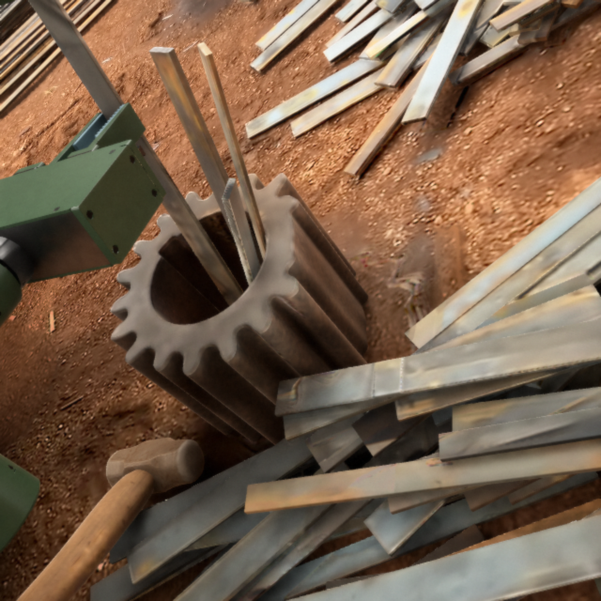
- What's the distance from my viewpoint to the hammer at 64,574?
A. 30 cm
B. 52 cm
C. 17 cm
D. 91 cm
- B
- Which of the surface at 2,197 and the surface at 84,586 is the camera farther from?
A. the surface at 84,586
B. the surface at 2,197
- A
- Relative to the camera, is the surface at 304,464 nearer than the surface at 6,223?
A. No
B. Yes
- A
- What's the distance from my viewpoint to the surface at 586,540?
A. 172 cm
B. 41 cm
C. 20 cm
D. 84 cm
- B
- What's the distance to the surface at 146,248 from the camera position?
A. 63 cm
B. 93 cm
- A
